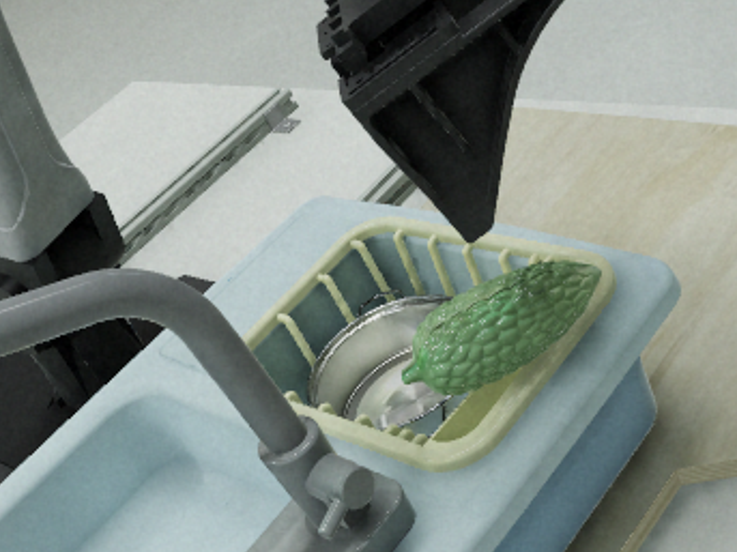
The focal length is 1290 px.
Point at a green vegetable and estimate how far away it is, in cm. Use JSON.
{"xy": [475, 357], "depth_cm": 55.9}
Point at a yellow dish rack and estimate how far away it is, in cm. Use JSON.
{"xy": [467, 426], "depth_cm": 58.6}
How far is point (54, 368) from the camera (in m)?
0.81
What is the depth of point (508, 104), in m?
0.48
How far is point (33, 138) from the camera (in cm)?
72.1
